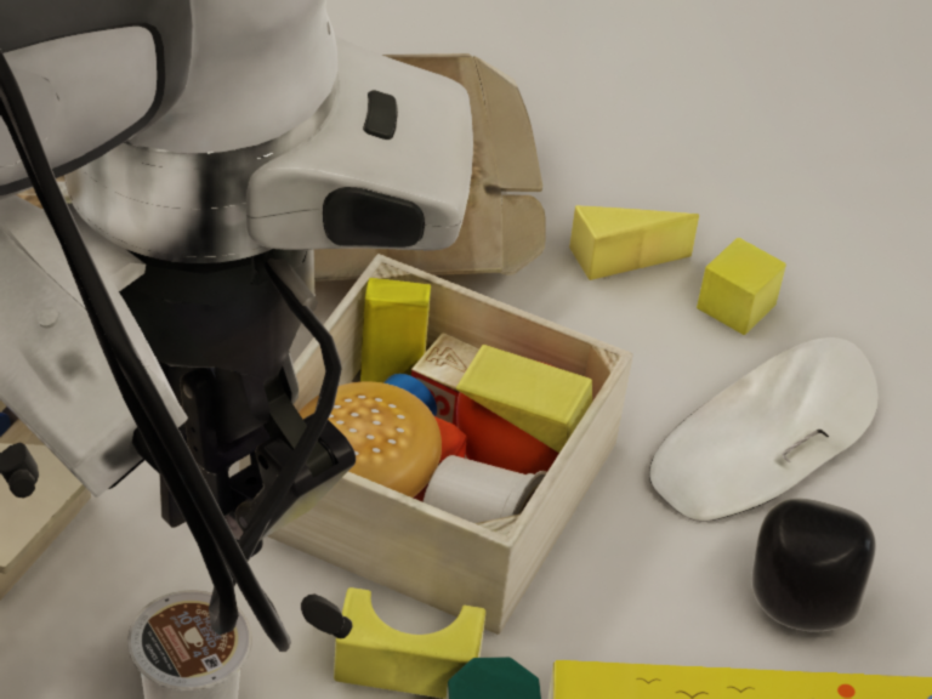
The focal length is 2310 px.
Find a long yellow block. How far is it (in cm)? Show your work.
Location: (545, 387)
Endpoints: (508, 420), (543, 363)
Size in pixels = sqrt((543 - 508)^2 + (420 - 363)^2) = 67 px
Physical size ≈ 3.2 cm
Distance = focal length * physical size / size in pixels = 2310 * 3.2 / 67 = 110.3 cm
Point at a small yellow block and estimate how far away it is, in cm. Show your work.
Location: (748, 288)
Endpoints: (720, 321), (761, 250)
Size in pixels = sqrt((761 - 720)^2 + (321 - 250)^2) = 82 px
Physical size ≈ 4.1 cm
Distance = focal length * physical size / size in pixels = 2310 * 4.1 / 82 = 115.5 cm
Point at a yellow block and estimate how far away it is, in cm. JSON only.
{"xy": [409, 666], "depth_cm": 97.4}
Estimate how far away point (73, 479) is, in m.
0.889
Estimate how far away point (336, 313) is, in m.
1.058
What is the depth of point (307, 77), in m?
0.694
